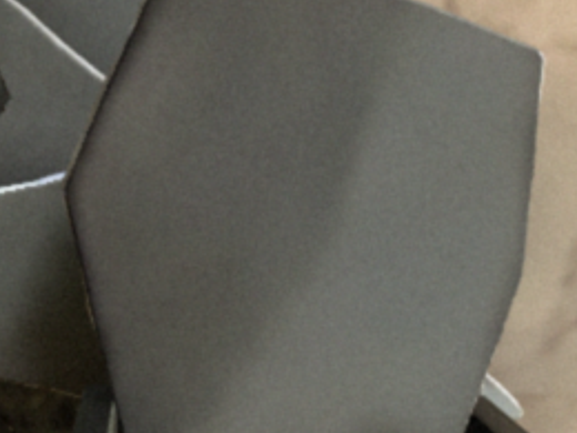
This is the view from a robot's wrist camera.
**Question:** What is the depth separation between the point at [220, 21] and the point at [65, 143], the farther of the two?
(A) 10.6 centimetres
(B) 5.8 centimetres
**Answer:** B

**Question:** Does the point at [16, 334] appear deeper in the image than the point at [271, 58]?
(A) Yes
(B) No
**Answer:** A

**Question:** Is the point at [156, 287] more distant from the camera than 5.5 centimetres?
(A) Yes
(B) No
**Answer:** A

**Question:** Work out how far the point at [447, 296] is from the camera's viewpoint.
(A) 4.1 centimetres
(B) 7.7 centimetres
(C) 14.4 centimetres
**Answer:** C

**Question:** How far back from the lens is the point at [405, 387]?
(A) 29.6 centimetres
(B) 14.5 centimetres
**Answer:** B

